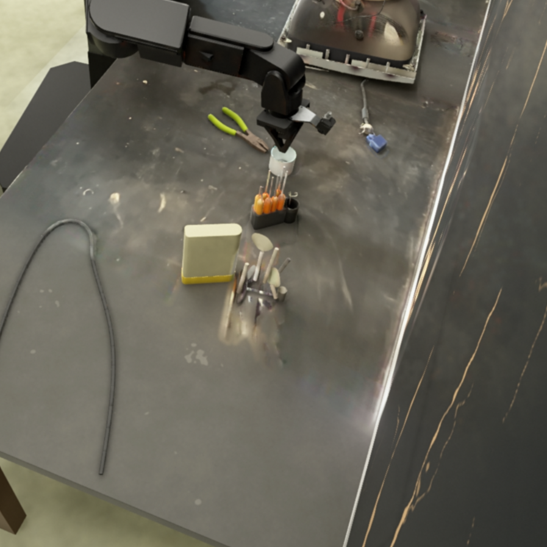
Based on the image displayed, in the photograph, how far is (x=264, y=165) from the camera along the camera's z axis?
1377 millimetres

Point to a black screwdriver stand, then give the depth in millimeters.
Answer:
[289, 217], 1280 millimeters

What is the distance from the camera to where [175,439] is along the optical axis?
101.4 centimetres

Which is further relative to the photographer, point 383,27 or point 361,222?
point 383,27

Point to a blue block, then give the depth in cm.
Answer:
[371, 139], 145.3 cm

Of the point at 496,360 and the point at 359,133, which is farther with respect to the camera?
the point at 359,133

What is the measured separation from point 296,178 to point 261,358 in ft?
1.402

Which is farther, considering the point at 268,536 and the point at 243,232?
the point at 243,232

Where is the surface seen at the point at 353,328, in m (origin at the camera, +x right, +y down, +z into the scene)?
(0.141, 0.097, 1.178)

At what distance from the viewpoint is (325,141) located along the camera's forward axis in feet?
4.747

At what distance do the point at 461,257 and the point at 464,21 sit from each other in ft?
3.838

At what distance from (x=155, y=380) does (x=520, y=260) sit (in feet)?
2.135

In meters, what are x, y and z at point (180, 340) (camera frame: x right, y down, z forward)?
(-0.155, 0.112, 1.114)

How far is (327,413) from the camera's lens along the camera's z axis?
3.533 feet

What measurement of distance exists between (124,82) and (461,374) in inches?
42.91

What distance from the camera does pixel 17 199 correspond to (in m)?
1.234

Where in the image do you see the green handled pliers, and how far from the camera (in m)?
[259, 143], 1.399 m

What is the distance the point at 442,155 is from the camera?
1.474 m

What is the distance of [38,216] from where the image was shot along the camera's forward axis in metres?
1.218

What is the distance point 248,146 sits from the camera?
1.403 m
